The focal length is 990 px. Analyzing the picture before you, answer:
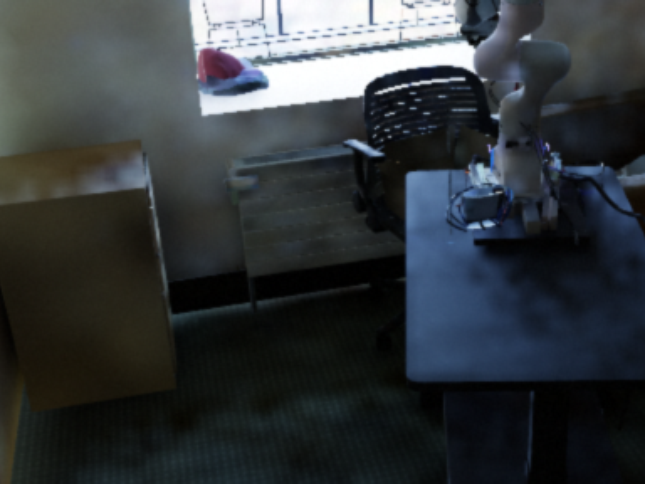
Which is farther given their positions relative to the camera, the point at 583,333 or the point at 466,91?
the point at 466,91

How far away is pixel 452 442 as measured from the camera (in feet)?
8.822

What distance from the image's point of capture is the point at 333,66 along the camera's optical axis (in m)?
3.885

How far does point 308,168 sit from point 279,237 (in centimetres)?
28.3

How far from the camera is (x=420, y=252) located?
2.527 m

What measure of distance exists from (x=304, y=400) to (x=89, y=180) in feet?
3.227

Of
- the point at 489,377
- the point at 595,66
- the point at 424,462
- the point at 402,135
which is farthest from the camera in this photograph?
the point at 595,66

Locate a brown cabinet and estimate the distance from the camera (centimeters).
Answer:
(88, 345), 321.7 centimeters

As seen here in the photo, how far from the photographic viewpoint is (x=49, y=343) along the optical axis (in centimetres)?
318.8

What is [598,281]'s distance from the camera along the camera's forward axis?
2343mm

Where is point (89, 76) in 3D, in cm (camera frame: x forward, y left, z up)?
(333.1, 77.8, 55.3)

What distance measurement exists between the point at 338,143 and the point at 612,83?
1.072m

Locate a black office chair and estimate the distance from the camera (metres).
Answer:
(377, 217), 3.389 metres

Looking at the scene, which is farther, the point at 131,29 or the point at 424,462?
the point at 131,29

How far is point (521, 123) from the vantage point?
263.9cm

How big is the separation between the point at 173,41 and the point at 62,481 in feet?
4.789

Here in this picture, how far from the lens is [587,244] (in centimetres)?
250.9

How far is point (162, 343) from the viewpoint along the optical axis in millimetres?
3266

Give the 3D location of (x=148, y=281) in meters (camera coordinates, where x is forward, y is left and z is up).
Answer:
(3.156, 0.551, -0.125)
